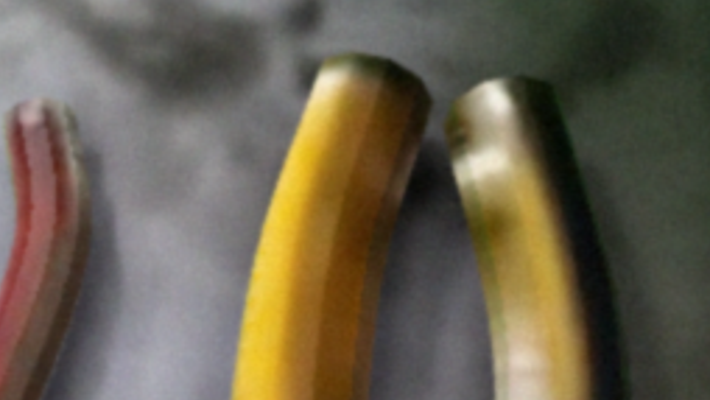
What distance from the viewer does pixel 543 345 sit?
17.2 centimetres

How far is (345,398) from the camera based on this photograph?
6.82 inches

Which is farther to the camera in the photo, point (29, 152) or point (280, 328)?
point (29, 152)

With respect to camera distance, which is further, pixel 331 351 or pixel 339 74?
pixel 339 74

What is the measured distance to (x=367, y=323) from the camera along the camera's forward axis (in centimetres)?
18.2

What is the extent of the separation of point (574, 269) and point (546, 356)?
0.012m

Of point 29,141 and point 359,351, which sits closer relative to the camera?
point 359,351

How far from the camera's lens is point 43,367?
0.187m

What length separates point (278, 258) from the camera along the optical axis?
182 mm

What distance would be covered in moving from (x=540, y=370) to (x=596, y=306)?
1.2 centimetres

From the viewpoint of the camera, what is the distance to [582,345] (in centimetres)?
17.2

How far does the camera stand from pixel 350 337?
17.7 cm

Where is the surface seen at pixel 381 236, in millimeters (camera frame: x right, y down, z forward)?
(3, 5, 188)

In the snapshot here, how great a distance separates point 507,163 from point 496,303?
19 millimetres

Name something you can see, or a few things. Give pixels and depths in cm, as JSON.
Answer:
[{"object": "yellow handled pliers", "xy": [328, 300], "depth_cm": 17.8}]

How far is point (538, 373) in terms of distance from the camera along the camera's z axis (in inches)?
6.72

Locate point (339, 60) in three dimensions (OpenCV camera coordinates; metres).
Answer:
(-0.002, -0.019, 0.197)
